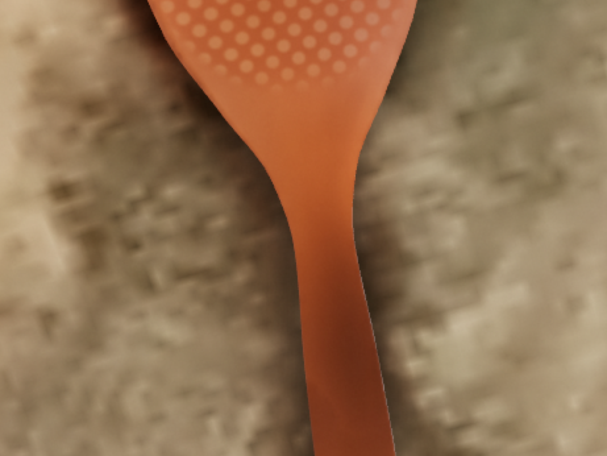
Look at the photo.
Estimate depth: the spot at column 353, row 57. Estimated at 300 mm.
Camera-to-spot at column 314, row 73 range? Depth: 303 mm.
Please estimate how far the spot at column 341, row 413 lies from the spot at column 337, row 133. Just about 77 mm.
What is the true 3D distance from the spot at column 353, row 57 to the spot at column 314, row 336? The distance is about 76 mm.
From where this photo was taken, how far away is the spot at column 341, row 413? The spot at column 341, row 413 sits about 308 mm away.
